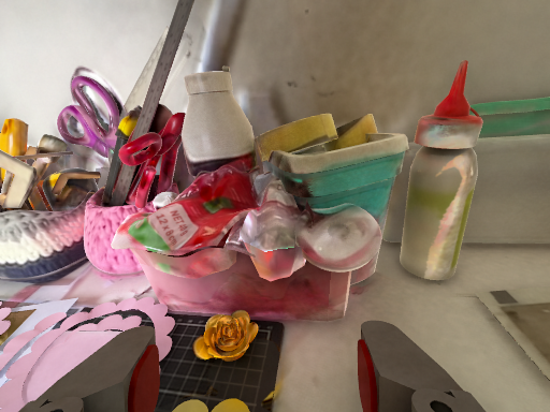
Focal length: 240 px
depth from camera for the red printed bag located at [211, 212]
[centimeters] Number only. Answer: 18.6
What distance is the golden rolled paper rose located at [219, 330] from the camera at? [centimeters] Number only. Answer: 18.5
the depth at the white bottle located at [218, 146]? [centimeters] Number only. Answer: 19.9
